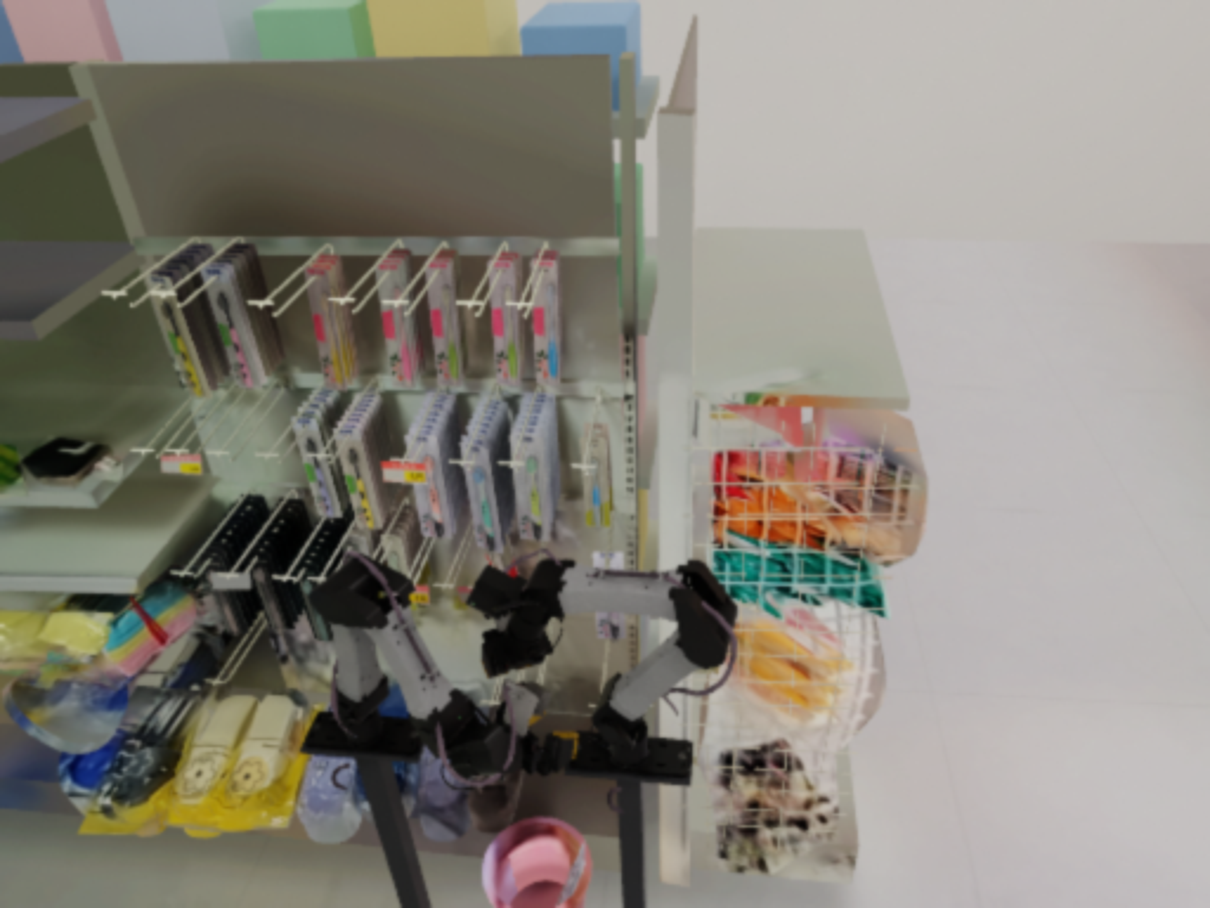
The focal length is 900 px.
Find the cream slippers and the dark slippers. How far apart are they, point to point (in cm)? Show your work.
Cream slippers: at (244, 790), depth: about 192.8 cm
Dark slippers: at (133, 795), depth: about 191.2 cm
Difference across the image: about 22.9 cm
Depth difference = 192.8 - 191.2 = 1.6 cm
Total distance = sqrt(difference across the image^2 + depth difference^2) = sqrt(22.9^2 + 1.6^2) = 23.0 cm
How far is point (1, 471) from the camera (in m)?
1.531
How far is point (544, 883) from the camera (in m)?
1.990
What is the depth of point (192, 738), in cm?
208.9
